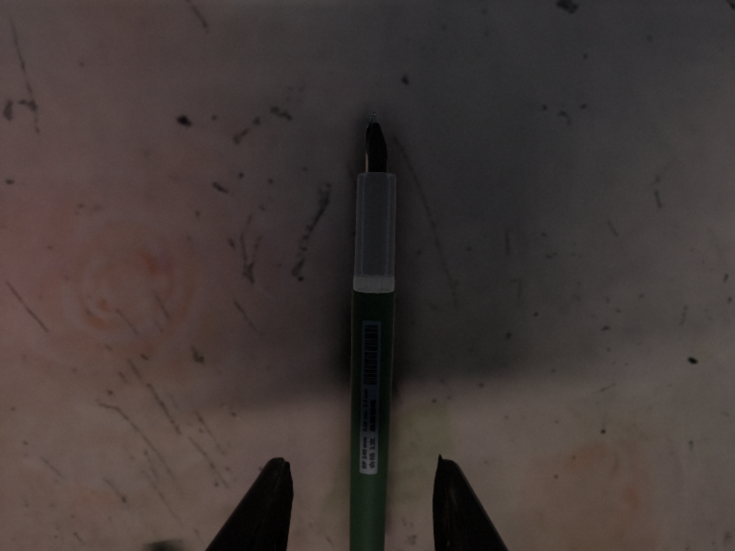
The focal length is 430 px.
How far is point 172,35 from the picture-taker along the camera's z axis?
0.115 m

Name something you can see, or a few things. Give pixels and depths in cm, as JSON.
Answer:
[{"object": "green pen", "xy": [364, 479], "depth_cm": 11.7}]

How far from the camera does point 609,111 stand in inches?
4.63

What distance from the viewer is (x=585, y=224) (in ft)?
0.396

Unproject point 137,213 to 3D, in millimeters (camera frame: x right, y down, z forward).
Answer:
(-65, -17, 120)

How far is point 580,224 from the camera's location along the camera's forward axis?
121mm

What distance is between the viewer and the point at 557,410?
0.127 meters

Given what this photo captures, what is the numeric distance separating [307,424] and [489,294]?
66mm

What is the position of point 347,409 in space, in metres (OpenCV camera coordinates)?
(-0.006, 0.040, 0.126)

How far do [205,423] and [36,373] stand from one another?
2.00 inches

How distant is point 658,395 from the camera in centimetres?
12.6

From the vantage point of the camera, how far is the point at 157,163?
119 millimetres

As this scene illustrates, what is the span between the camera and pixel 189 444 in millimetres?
127

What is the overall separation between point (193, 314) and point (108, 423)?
0.042 meters

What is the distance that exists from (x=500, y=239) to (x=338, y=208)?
0.047 meters
